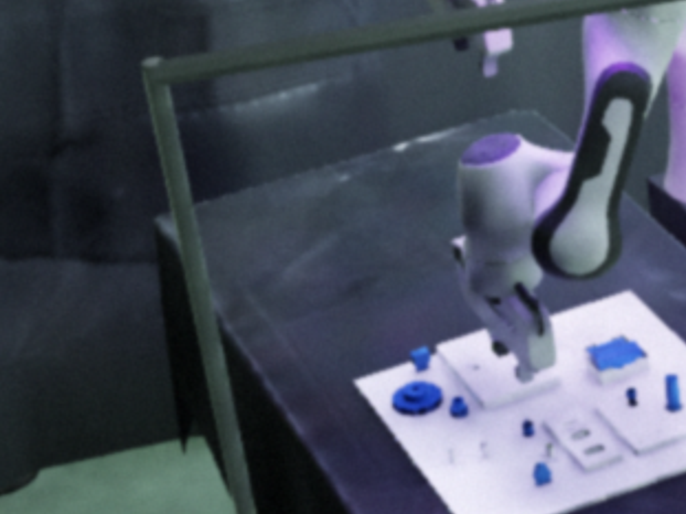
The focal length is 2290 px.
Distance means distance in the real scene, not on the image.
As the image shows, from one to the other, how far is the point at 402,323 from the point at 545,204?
48.5 cm

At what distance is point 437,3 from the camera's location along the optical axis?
2987mm

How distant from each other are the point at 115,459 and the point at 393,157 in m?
1.035

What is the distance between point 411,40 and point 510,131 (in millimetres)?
1855

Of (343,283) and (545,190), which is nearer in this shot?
(545,190)

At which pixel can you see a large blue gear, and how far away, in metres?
(406, 402), 2.797 metres

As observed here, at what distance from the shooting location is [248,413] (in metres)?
3.008

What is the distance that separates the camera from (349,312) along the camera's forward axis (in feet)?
9.958

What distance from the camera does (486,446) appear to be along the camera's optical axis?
2680 millimetres

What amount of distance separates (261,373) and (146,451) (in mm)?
1275

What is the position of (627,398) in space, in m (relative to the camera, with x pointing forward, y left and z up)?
(2.738, -0.339, -0.168)

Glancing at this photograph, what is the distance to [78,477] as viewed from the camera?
4124 mm

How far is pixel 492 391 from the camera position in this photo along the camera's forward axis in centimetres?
278.4

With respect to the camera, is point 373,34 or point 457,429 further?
point 457,429

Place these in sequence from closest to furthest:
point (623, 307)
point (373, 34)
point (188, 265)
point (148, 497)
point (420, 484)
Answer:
point (373, 34), point (188, 265), point (420, 484), point (623, 307), point (148, 497)

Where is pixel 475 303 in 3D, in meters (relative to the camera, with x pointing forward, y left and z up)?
(2.758, -0.159, -0.056)

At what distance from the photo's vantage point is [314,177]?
3.382m

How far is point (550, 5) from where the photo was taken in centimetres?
153.4
